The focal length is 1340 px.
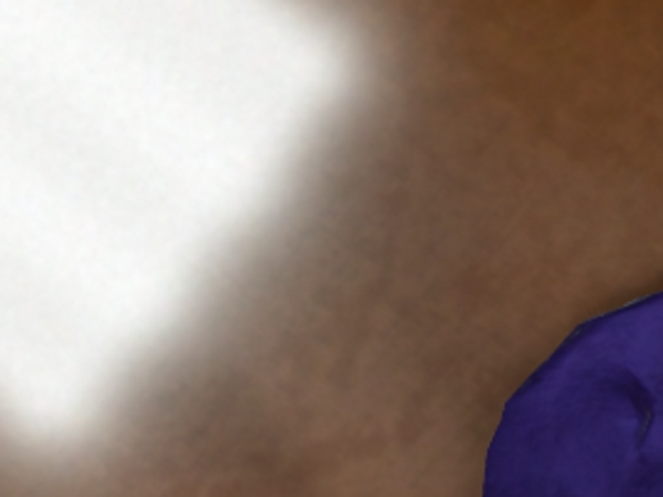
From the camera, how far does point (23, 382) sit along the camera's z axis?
0.250 metres

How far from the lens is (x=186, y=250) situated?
0.247m

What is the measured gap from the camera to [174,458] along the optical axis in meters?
0.249

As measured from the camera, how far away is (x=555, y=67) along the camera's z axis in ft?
0.787

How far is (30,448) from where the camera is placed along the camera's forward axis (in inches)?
9.88

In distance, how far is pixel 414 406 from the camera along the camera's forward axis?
0.245 meters

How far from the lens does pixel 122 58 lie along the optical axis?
9.69 inches

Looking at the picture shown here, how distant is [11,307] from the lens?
0.250 meters

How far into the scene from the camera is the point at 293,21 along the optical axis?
0.243m
